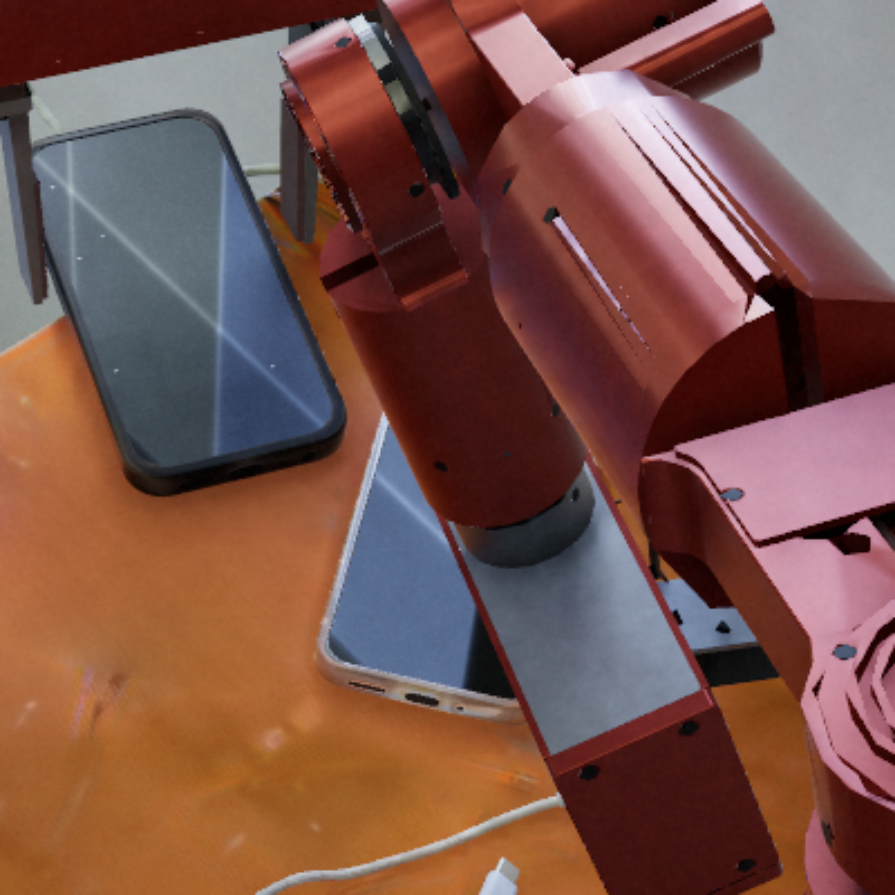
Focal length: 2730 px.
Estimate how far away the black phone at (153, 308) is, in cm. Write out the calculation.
Physical size ≈ 8.5 cm
Edge pixels: (73, 338), (283, 261)
Size in the image = √((283 − 73)² + (338 − 261)²) = 224 px
Depth = focal length × physical size / size in the image = 2730 × 8.5 / 224 = 103.6 cm
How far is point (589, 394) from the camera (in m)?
0.47
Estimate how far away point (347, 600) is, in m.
0.93
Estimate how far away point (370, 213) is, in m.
0.59
